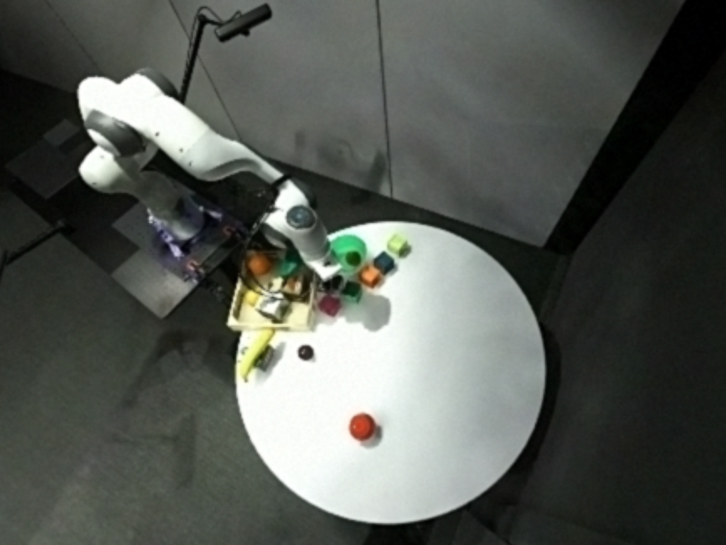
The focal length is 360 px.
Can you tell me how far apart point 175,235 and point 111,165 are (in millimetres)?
340

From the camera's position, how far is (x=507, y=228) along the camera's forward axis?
2.108m

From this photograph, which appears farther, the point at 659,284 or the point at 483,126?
the point at 483,126

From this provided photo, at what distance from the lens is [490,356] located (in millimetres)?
1098

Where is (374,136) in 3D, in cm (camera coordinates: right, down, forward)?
(7.2, -73.6, 204.5)

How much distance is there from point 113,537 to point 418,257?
1896 millimetres

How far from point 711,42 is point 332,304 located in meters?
1.381

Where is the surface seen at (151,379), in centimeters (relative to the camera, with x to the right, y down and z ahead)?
(-116.5, 60.9, 198.1)

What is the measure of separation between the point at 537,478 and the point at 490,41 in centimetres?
148.5

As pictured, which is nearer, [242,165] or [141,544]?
[242,165]

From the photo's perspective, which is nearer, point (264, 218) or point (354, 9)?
point (264, 218)

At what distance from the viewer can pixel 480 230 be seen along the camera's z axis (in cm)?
221.3

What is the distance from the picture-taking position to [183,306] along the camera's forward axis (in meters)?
2.197

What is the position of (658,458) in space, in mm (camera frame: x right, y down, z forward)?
(441, 280, 499)

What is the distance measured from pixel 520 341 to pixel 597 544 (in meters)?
0.652

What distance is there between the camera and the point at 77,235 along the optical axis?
1.491 meters

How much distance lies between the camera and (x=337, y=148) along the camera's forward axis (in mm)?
2278

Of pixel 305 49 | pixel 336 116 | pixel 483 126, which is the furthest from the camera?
pixel 336 116

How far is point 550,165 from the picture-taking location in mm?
1642

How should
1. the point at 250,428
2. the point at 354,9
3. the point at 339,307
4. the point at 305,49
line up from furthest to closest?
the point at 305,49 > the point at 354,9 > the point at 339,307 > the point at 250,428

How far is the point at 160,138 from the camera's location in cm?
78.8

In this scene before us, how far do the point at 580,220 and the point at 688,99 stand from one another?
0.695 metres

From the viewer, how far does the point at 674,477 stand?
449 millimetres
